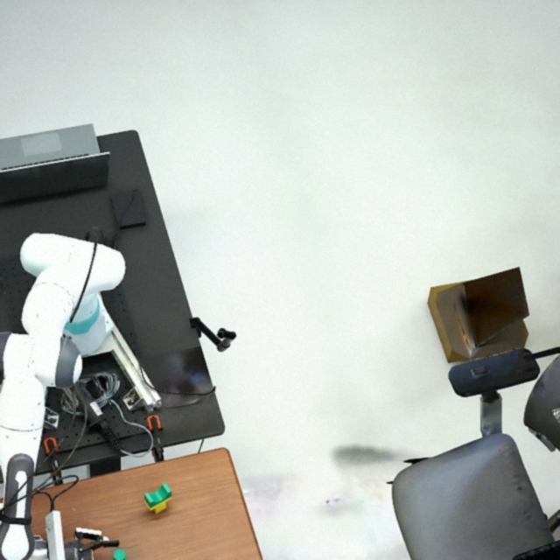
d(the green arch block @ column 154, row 498, the carton @ column 495, row 306): 4.6 ft.
depth of pixel column 449, row 554: 15.0 ft.
distance pixel column 139, row 507 to the grey chair @ column 467, row 519: 2.9 ft.
distant one of the carton @ column 495, row 306, the green arch block @ column 154, row 498: The carton.
camera depth of pixel column 451, row 347: 17.9 ft.
pixel column 241, row 530 depth estimate: 14.2 ft.
